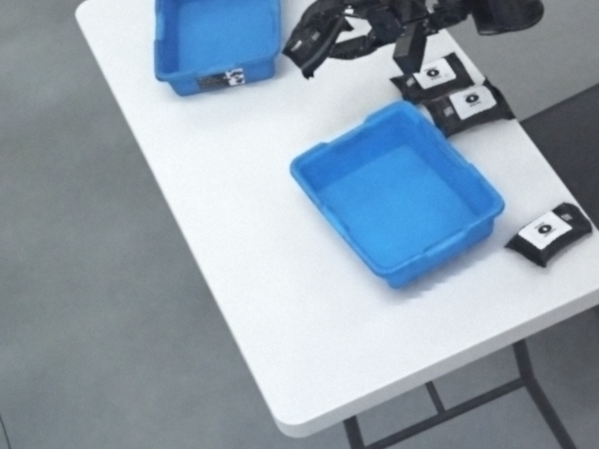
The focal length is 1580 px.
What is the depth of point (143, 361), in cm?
357.1
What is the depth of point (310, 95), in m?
2.865
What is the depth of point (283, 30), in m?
3.006
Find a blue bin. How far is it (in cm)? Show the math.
Position in the image: (193, 17)
Edges: (154, 35), (280, 11)
Size in the image = √((280 − 154)² + (35 − 11)²) = 128 px
Real size ≈ 24.3 cm
Distance from the camera = focal length × real size ÷ size in the image = 1580 × 24.3 ÷ 128 = 300.0 cm
